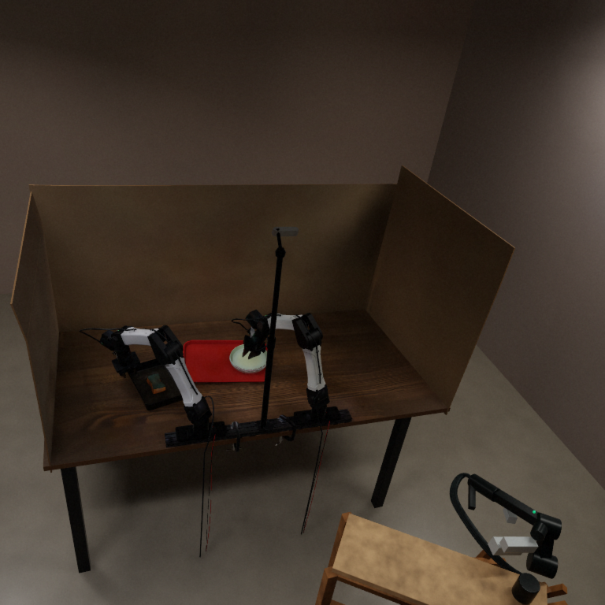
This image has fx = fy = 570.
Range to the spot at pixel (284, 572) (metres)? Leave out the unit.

2.67

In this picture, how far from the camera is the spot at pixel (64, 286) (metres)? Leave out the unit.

2.62

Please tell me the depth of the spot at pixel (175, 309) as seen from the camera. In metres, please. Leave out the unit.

2.86

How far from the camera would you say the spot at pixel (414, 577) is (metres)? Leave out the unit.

1.84

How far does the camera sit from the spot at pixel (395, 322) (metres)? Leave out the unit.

2.96

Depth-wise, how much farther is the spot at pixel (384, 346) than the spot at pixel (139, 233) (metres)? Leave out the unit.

0.40

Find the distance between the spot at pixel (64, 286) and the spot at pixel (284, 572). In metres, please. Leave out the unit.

1.68

